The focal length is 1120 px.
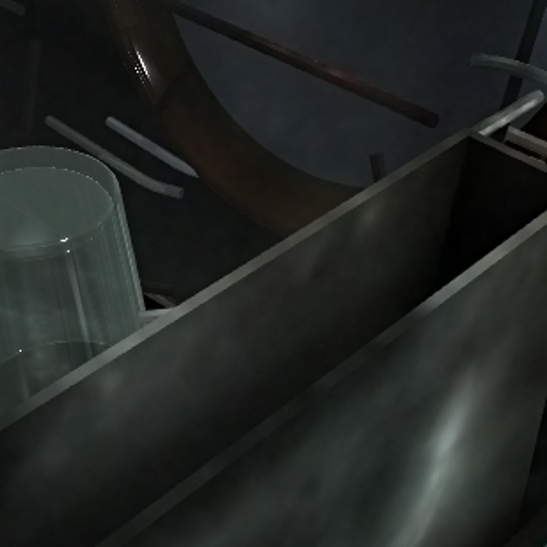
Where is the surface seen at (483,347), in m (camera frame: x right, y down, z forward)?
(0.049, 0.017, 0.255)

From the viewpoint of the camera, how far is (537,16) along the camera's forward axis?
32.0 centimetres

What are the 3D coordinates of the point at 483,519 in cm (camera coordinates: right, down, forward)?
(6.0, 7.0, 31.3)

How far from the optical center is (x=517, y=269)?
0.250m

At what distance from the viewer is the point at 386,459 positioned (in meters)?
0.243

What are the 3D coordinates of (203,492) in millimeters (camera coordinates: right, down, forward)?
(-12, 38, 191)

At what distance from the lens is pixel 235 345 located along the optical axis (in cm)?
24.4

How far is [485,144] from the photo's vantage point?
0.908 feet

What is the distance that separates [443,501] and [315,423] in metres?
0.085

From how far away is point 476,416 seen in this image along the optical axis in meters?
0.272

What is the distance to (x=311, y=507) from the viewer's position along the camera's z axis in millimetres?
226

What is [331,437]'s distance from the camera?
0.218m

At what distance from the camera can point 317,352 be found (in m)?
0.271
